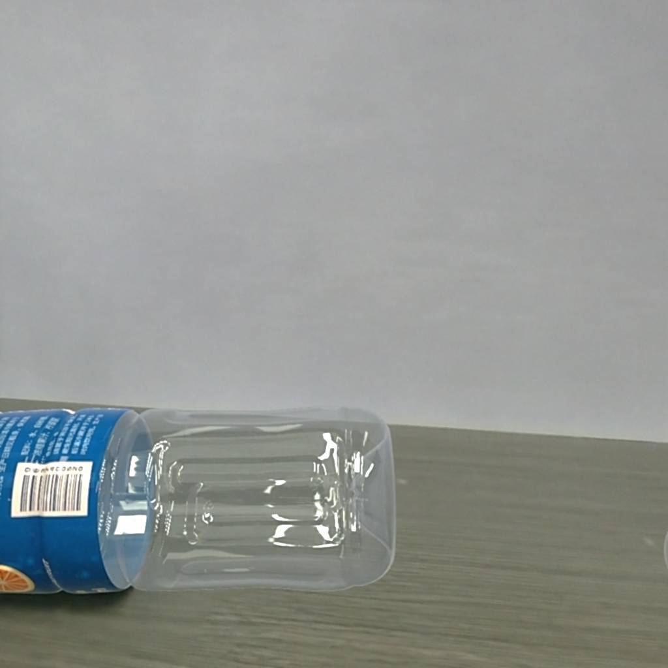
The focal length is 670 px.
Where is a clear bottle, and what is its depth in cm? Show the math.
Pixel: (334, 501)
Edge pixels: (196, 410), (198, 589)
Span in pixels = √((198 − 196)² + (589 − 410)²) = 179 px
Physical span ≈ 6.0 cm
Depth = focal length × physical span ÷ span in pixels = 670 × 6.0 ÷ 179 = 22.5 cm
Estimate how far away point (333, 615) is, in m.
0.228
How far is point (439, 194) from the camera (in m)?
0.391
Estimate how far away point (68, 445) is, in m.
0.219
